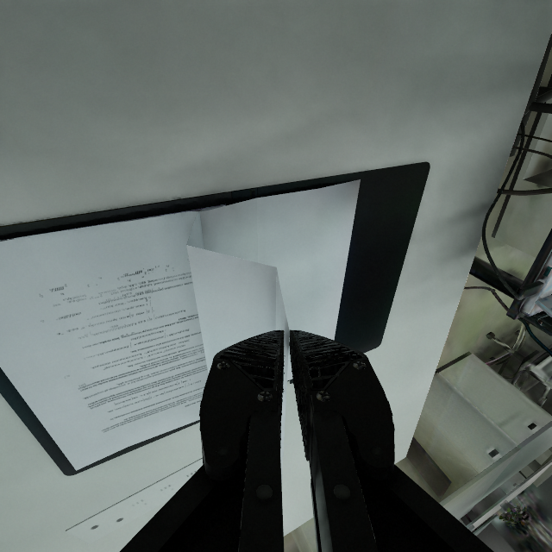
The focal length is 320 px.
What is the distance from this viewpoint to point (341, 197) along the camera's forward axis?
0.349 m

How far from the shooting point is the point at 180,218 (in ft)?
0.893

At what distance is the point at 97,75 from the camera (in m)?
0.209

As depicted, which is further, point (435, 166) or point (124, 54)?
point (435, 166)

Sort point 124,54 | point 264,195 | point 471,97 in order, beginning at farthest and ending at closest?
1. point 471,97
2. point 264,195
3. point 124,54

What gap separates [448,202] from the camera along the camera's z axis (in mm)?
447

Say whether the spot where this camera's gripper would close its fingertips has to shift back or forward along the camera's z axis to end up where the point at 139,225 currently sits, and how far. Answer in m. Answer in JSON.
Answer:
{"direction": "forward", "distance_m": 0.089}

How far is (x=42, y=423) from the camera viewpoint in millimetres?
320

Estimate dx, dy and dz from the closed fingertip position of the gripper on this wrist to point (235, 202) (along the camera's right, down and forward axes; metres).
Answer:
(-0.044, -0.103, 0.127)

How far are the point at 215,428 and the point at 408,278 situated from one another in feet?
1.560

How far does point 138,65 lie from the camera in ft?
0.709

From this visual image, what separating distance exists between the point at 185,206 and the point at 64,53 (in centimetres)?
12.4

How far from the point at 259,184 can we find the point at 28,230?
0.617ft

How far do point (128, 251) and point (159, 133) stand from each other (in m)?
0.099

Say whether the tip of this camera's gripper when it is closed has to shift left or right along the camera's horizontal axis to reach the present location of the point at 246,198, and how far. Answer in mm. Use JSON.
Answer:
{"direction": "left", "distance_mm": 34}

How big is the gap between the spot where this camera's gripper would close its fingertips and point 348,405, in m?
0.079

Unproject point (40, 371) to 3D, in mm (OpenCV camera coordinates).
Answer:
(-215, 87, 291)

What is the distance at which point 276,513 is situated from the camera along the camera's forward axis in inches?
2.47

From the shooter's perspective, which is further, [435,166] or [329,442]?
[435,166]

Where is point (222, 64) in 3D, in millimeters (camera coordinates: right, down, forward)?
(-40, -159, 237)

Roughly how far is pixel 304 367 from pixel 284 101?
0.241 meters

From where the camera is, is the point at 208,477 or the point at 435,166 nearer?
the point at 208,477

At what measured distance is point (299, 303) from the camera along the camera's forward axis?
1.325 feet

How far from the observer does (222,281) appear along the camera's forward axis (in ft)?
0.752

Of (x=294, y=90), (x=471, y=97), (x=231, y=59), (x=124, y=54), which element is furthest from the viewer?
(x=471, y=97)

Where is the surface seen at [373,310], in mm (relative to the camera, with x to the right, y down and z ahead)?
(155, 55, 503)

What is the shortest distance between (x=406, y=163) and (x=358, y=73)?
4.97 inches
